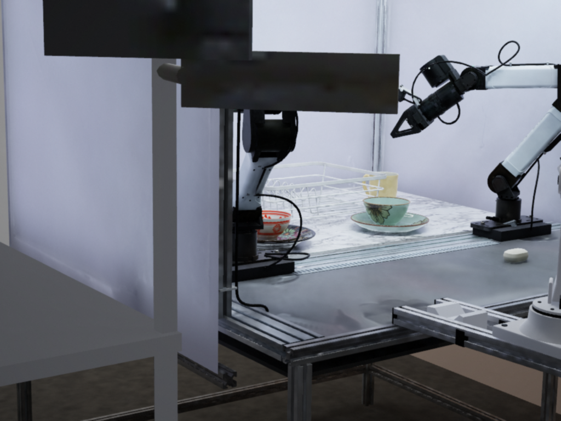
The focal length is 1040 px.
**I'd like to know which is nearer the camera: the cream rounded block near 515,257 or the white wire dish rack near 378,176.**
the cream rounded block

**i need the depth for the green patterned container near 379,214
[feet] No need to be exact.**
roughly 9 feet

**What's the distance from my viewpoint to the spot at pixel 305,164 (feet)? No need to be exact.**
roughly 10 feet

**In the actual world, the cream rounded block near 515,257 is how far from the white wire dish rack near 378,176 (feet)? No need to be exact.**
roughly 2 feet

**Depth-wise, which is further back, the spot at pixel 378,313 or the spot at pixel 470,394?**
the spot at pixel 470,394

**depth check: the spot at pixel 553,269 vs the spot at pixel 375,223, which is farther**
the spot at pixel 375,223

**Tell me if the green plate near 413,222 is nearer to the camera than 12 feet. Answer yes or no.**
yes

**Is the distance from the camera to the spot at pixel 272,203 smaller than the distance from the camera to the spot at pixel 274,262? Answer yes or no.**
no

